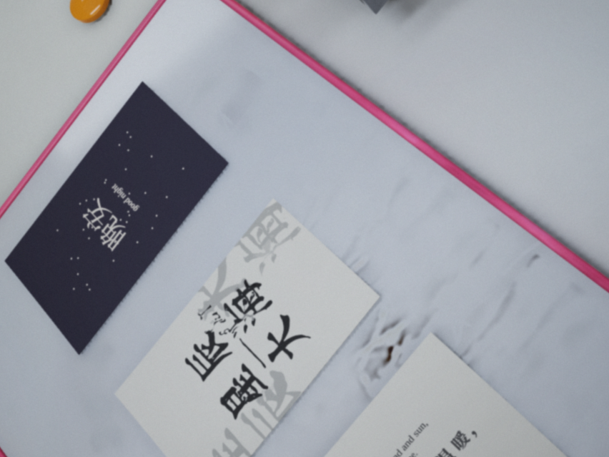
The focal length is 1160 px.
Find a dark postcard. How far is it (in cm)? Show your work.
Position in the image: (110, 252)
Edge pixels: (41, 307), (185, 121)
Size in the image = √((185 - 41)² + (307 - 121)²) = 235 px
Real size ≈ 14.3 cm
Distance from the camera = focal length × real size / size in the image = 1160 × 14.3 / 235 = 70.6 cm
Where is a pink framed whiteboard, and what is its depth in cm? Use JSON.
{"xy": [344, 151], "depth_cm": 63.4}
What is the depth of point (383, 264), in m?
0.60
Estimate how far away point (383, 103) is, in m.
0.64
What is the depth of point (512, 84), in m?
0.61
